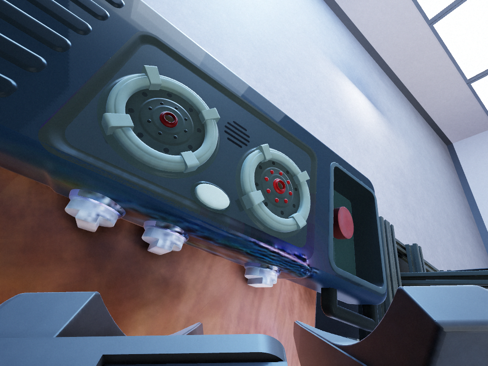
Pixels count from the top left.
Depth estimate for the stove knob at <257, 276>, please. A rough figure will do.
Approximately 0.18 m

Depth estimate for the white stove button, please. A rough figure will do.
Approximately 0.17 m

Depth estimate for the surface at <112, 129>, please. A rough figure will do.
Approximately 0.14 m

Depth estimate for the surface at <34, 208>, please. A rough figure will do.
Approximately 0.14 m

